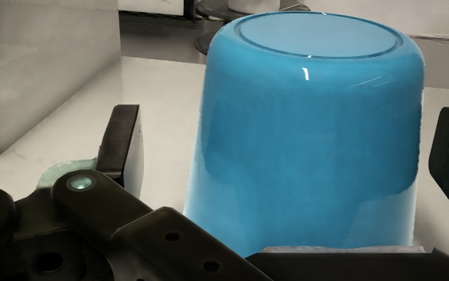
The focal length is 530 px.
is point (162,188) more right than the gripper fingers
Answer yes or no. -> no
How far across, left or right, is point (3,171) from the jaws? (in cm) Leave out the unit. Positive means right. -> -11.3
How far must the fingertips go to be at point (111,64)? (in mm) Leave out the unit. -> 222
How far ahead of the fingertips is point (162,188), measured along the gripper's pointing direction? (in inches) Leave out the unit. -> 1.6
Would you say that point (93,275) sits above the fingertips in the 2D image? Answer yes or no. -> no
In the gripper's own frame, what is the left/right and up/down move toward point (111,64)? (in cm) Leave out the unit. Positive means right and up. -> (-8.7, -5.7)
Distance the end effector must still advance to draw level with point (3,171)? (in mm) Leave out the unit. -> 55
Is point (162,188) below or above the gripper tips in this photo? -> below
